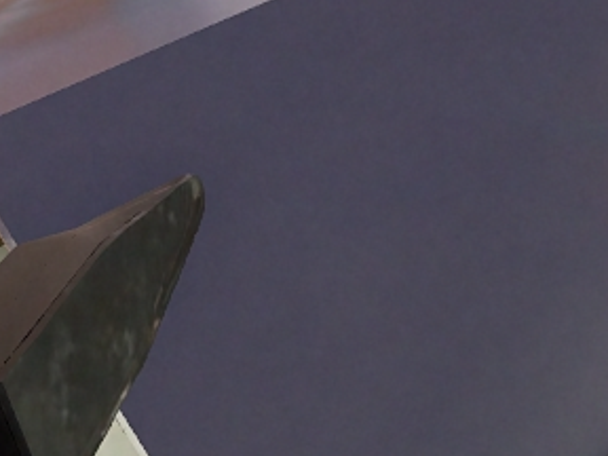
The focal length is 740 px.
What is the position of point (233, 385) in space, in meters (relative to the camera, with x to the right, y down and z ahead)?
(-0.018, 0.041, 0.203)

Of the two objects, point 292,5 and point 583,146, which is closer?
point 292,5

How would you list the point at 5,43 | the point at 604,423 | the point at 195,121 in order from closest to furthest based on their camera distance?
the point at 195,121, the point at 5,43, the point at 604,423

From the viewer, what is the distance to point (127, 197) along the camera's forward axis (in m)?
0.174

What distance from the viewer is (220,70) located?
0.176 meters

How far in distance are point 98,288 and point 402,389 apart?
15.6cm

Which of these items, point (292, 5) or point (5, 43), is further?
point (5, 43)

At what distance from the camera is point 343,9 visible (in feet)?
0.612

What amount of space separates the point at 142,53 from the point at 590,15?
5.88 inches

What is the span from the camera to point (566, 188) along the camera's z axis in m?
0.250

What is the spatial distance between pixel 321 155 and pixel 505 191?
73 mm

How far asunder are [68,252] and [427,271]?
14.4cm

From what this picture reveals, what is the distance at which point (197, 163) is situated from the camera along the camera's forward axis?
18.0 centimetres

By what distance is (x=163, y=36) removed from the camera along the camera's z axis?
0.576ft

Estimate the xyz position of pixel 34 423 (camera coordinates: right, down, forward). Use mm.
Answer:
(-28, 20, 85)

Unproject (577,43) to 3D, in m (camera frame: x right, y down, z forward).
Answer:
(0.091, -0.062, 0.233)

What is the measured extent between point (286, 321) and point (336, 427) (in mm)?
42

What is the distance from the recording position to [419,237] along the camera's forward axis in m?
0.222

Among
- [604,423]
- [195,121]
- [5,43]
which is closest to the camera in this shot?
[195,121]

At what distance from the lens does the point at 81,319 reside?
0.309ft

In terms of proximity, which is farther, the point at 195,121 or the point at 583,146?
the point at 583,146

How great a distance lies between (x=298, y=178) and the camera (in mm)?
195

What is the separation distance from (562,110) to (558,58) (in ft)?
0.061
